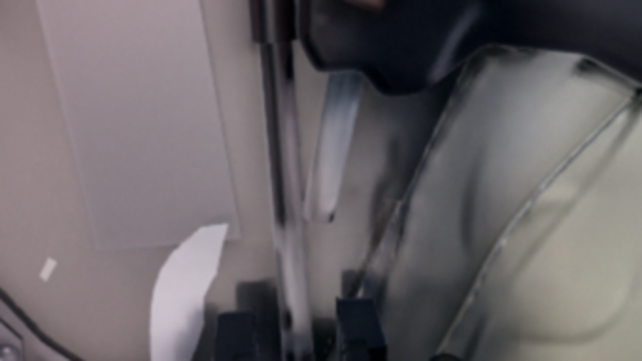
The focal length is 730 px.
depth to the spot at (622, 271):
185 mm
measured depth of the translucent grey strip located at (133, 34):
164 mm
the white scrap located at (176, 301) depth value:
185 mm
